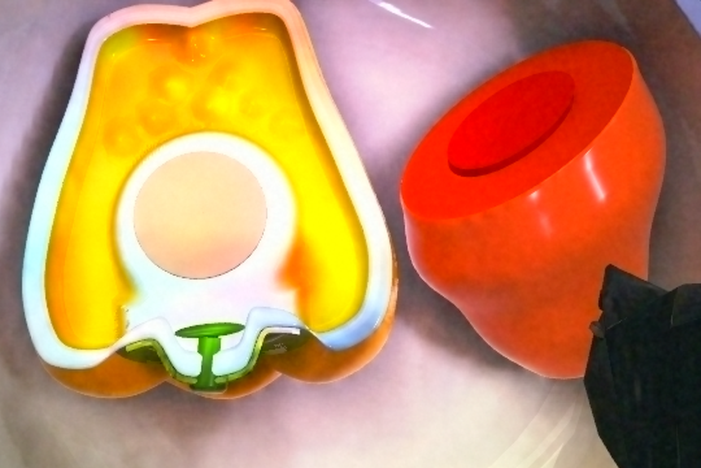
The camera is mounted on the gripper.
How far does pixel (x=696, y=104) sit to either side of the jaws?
5.7 centimetres to the right.
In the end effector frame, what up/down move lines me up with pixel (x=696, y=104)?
1.2 centimetres up.
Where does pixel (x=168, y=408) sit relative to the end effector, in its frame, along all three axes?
1.7 centimetres to the left; 3.6 centimetres down; 5.0 centimetres forward.
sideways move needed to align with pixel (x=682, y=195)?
5.8 centimetres to the right.
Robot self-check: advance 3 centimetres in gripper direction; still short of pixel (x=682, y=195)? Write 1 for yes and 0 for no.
1
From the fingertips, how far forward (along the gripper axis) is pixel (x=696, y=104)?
4.7 centimetres.
